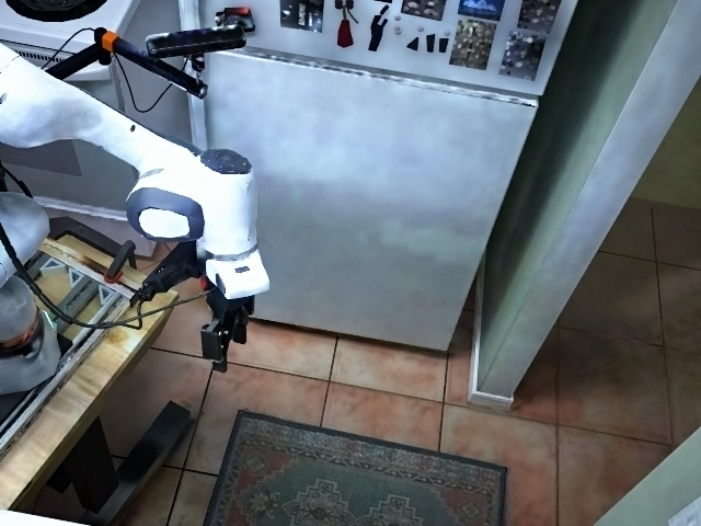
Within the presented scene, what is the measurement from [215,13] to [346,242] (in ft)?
2.386

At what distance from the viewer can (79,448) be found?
5.596ft

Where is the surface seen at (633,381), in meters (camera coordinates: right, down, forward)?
(0.893, 0.375, 2.542)

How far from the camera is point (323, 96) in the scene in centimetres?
171.5

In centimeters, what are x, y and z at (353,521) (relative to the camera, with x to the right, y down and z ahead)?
(0.7, 70.0, 218.9)

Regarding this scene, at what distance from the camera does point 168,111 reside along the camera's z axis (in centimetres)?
244.8

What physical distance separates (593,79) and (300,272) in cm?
93.1

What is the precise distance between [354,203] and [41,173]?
37.24 inches

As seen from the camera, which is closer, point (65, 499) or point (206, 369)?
point (65, 499)

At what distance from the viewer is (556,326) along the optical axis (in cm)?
263.5

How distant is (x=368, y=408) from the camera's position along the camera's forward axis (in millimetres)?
2395

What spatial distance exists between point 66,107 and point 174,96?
1.463m

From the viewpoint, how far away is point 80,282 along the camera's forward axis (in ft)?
5.502

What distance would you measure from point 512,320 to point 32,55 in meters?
1.357

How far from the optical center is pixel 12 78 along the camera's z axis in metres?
1.014

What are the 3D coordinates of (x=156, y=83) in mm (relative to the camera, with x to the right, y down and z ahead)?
(-548, -505, 2273)

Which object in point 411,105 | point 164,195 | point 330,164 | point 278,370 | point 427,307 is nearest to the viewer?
point 164,195

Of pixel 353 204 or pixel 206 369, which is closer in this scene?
pixel 353 204

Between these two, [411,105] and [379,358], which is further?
[379,358]

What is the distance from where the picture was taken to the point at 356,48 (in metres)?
1.601

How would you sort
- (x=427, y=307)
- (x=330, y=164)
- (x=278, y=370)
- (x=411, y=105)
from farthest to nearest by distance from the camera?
(x=278, y=370) → (x=427, y=307) → (x=330, y=164) → (x=411, y=105)

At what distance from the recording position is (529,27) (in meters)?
1.502

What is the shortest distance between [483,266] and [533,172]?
0.544m
